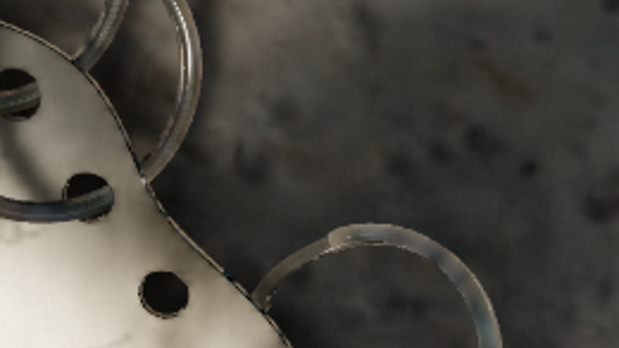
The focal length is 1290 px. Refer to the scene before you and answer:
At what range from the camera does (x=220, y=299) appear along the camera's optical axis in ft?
0.334

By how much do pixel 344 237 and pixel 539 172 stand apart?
16 millimetres

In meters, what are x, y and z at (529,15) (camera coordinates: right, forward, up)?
(0.017, 0.099, 0.012)

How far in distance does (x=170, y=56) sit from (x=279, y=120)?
10 mm

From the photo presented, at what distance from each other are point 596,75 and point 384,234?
2.1 centimetres

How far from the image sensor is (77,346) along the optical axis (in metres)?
0.104

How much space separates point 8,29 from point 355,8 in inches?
1.04

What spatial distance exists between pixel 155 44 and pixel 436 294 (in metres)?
0.030

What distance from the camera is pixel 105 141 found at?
0.100 meters

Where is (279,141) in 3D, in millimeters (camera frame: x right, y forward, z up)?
(-2, 104, 3)

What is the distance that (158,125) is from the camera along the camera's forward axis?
0.344 feet

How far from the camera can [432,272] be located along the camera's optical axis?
0.344 ft

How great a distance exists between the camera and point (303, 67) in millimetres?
102

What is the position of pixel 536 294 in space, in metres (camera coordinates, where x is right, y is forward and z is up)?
(0.018, 0.104, -0.010)

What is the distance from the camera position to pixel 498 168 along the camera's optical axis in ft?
0.335

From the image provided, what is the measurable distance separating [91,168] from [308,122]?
0.057ft

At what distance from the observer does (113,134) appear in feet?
0.326

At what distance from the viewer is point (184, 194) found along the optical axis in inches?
4.17
